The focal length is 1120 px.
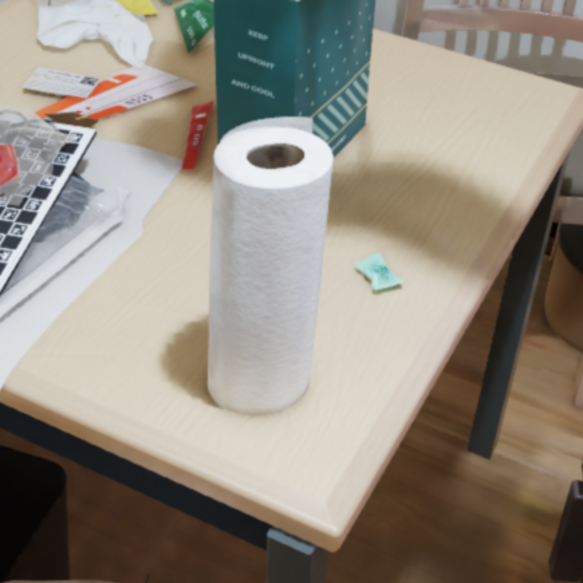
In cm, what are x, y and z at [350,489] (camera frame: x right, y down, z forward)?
(5.5, 18.3, 105.5)

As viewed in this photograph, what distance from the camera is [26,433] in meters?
1.170

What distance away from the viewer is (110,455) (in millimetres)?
1119

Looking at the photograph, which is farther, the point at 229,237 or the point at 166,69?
the point at 166,69

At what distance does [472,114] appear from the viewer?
156.4cm

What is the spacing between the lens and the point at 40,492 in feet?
5.258

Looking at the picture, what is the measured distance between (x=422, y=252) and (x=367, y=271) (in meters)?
0.086

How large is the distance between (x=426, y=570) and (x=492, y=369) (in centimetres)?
35.8

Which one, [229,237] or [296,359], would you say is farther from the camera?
[296,359]

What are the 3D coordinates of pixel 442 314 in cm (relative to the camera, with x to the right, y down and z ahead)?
(16.8, 2.5, 124.3)

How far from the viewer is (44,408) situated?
112.2cm

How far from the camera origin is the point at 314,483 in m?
1.058

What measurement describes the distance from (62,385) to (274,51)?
0.442 metres

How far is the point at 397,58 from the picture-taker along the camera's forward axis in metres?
1.676

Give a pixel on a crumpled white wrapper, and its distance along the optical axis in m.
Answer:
(127, 42), 1.645 m

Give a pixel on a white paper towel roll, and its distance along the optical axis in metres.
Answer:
(262, 271), 0.987 metres

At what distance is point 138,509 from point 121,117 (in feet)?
2.533

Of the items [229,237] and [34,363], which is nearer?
[229,237]

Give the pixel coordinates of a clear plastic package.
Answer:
(75,215)

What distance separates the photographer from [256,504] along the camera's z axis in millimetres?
1048
